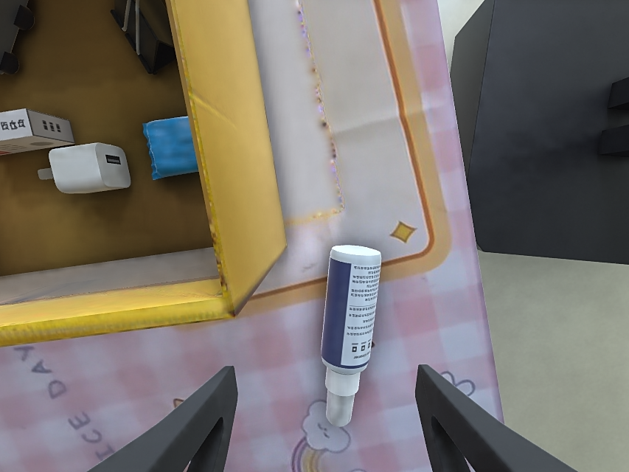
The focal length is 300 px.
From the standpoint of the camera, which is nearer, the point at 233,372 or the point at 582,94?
the point at 233,372

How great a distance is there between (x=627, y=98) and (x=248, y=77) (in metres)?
0.79

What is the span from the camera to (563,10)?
1.972 ft

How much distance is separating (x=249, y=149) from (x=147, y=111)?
0.339ft

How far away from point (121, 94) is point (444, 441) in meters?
0.24

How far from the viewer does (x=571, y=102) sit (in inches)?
24.59

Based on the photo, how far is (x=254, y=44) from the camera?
0.18 meters

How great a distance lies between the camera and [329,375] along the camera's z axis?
0.634ft

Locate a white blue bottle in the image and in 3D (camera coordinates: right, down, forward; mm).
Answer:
[341,304], at (15, 40, 177)

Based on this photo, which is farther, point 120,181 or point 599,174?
point 599,174

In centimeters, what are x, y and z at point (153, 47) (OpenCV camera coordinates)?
(-9.0, -10.5, 17.0)

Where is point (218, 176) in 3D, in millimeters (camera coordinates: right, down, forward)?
(-30, -18, 93)

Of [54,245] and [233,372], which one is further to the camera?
[54,245]

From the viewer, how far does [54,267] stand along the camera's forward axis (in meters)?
0.21

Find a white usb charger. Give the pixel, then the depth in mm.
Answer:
[82, 177], 174 mm

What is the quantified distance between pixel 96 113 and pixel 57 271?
0.342ft

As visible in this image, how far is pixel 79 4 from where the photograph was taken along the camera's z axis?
0.19 meters

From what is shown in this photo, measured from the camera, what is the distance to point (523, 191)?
65.5 cm

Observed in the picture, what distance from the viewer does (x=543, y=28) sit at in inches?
23.92
